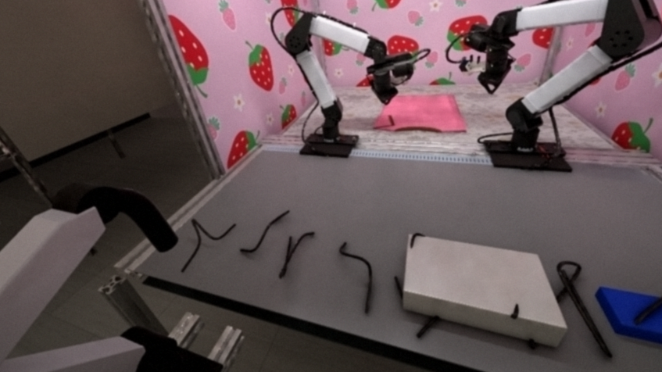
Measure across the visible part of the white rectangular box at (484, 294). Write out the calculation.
Physical size ≈ 13.3 cm
Edges: (476, 327), (496, 247)
Apparent size = √((496 − 476)² + (327 − 247)²) = 82 px
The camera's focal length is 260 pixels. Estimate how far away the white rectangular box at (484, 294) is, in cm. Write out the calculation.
Distance from the camera = focal length × physical size / apparent size = 260 × 13.3 / 82 = 42.2 cm
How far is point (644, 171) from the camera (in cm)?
66.1
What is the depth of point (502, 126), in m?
0.95
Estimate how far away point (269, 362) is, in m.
1.04
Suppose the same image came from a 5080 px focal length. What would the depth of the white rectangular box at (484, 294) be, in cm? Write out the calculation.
Distance from the camera = focal length × physical size / apparent size = 5080 × 13.3 / 82 = 824.0 cm
